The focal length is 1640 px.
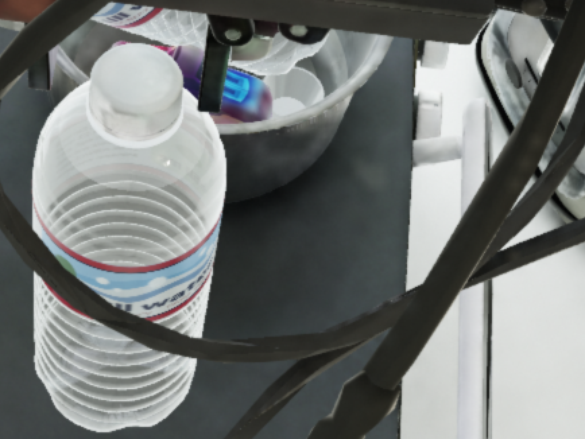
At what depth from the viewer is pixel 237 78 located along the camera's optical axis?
686 millimetres

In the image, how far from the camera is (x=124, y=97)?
49.2cm

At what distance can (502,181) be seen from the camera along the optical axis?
0.236 m

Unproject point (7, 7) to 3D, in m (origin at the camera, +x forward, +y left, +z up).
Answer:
(0.310, 0.054, 0.040)

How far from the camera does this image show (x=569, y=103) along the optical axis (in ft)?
3.044

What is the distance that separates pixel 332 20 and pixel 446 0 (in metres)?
0.025

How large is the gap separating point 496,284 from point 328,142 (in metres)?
0.263

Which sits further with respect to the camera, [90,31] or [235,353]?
[90,31]

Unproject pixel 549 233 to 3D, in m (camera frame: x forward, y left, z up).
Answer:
(0.369, -0.058, -0.003)

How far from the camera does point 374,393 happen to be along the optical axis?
24.3cm

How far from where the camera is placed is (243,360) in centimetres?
35.4

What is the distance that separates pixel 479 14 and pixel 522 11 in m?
0.017

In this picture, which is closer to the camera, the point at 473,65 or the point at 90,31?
the point at 90,31

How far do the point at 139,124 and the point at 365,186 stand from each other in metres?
0.242

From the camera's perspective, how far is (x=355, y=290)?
0.692 meters

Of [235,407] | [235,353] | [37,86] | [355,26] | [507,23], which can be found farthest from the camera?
[507,23]

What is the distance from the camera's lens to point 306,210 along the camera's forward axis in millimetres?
710

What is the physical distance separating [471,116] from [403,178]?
46 millimetres

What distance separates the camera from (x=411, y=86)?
75.5 cm

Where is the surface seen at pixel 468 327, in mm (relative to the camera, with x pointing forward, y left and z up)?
(684, -73, -45)

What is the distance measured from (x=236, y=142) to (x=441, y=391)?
0.984 ft

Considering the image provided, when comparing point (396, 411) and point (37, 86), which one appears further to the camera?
point (396, 411)

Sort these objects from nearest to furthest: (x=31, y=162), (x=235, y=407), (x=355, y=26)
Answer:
(x=355, y=26), (x=235, y=407), (x=31, y=162)
